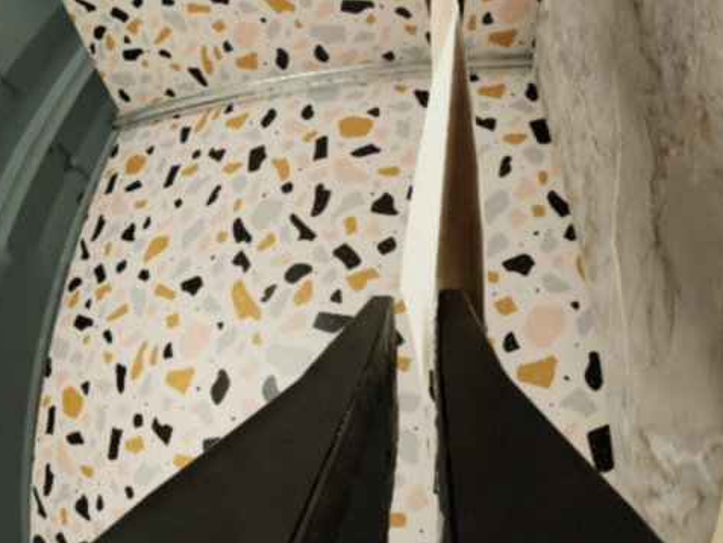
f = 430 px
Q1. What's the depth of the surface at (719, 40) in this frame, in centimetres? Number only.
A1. 15.7

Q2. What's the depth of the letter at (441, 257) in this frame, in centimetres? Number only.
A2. 14.5

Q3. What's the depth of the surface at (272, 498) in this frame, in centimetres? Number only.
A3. 3.4

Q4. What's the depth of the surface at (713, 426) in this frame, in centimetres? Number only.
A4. 20.0

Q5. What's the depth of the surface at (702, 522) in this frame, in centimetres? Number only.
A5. 19.6

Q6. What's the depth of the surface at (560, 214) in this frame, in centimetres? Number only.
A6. 56.4

